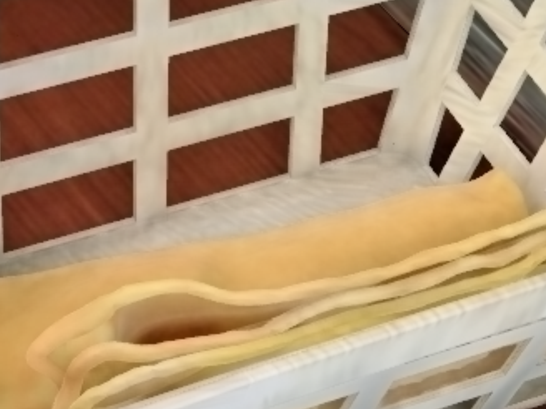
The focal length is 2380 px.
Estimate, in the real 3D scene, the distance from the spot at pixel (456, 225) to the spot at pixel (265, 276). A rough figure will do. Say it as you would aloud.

Three centimetres.

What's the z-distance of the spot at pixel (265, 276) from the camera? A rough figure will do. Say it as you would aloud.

Forty centimetres.

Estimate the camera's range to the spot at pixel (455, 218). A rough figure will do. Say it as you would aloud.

Forty centimetres.

